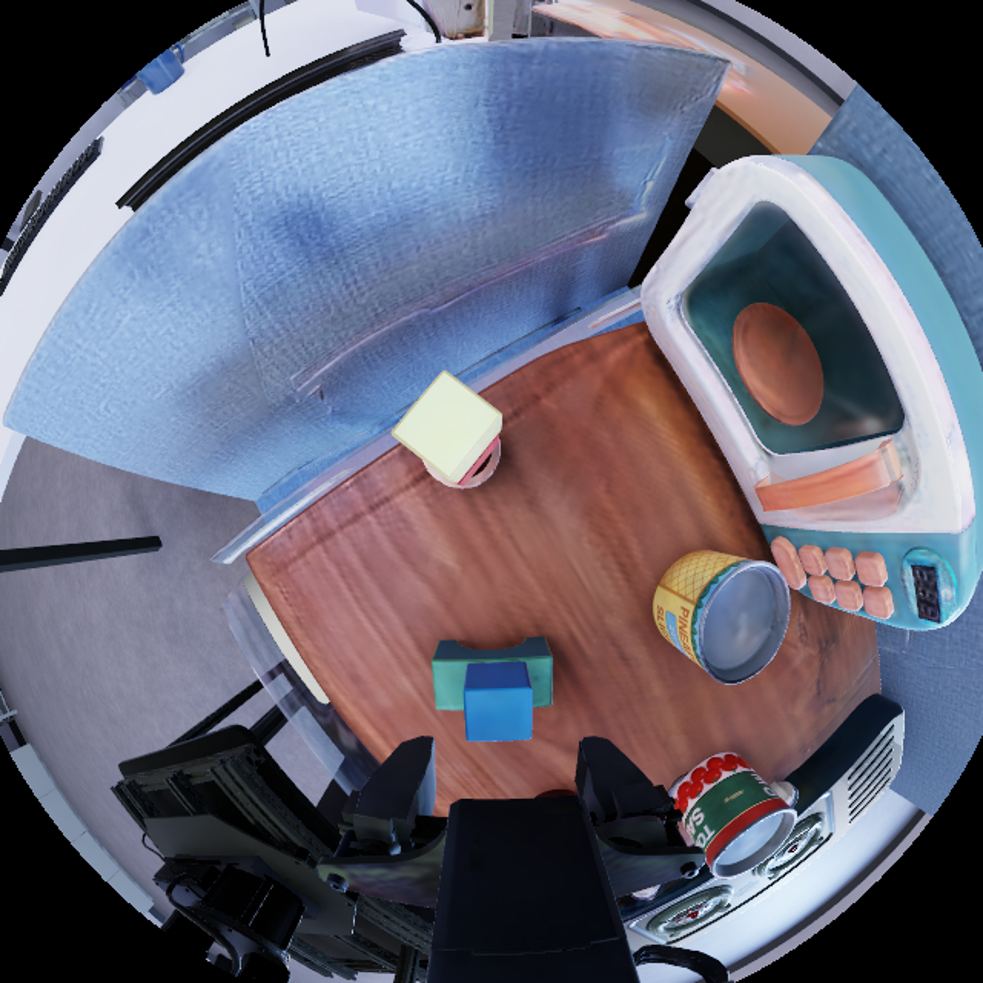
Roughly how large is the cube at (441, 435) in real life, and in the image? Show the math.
Actual size: about 3.1 cm
Edges: (422, 460), (476, 393)
Size in the image = sqrt((476 - 422)^2 + (460 - 393)^2) = 86 px
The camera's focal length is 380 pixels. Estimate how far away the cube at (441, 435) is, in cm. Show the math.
Distance from the camera = focal length * actual size / size in the image = 380 * 3.1 / 86 = 13.7 cm
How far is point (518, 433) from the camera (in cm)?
20.8
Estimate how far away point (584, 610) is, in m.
0.206
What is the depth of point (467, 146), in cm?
18.1
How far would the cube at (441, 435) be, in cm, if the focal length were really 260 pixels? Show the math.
Distance from the camera = focal length * actual size / size in the image = 260 * 3.1 / 86 = 9.4 cm
